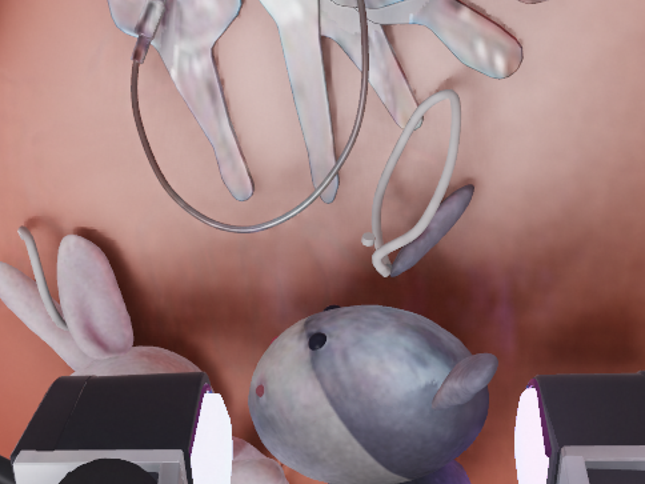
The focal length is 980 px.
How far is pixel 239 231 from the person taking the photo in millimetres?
184

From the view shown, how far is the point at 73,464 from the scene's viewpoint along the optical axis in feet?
0.511

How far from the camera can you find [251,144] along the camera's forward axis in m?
0.206

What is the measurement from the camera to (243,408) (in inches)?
9.06

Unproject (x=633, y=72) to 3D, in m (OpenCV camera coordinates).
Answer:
(0.059, -0.032, 0.185)

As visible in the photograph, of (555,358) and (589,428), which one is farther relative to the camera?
(555,358)

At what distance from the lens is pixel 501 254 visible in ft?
0.668

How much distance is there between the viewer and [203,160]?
0.686ft

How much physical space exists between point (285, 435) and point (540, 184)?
0.072 m

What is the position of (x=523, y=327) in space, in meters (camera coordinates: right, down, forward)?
(0.043, 0.018, 0.209)

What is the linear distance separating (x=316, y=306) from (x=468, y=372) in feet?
0.233

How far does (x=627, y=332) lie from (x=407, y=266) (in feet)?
0.172

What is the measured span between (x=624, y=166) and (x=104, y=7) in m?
0.108

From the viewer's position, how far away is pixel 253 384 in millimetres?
182

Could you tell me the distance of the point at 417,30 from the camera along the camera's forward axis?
19.0cm

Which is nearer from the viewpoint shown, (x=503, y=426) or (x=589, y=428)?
(x=589, y=428)

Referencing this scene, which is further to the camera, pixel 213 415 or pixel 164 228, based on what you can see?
pixel 164 228
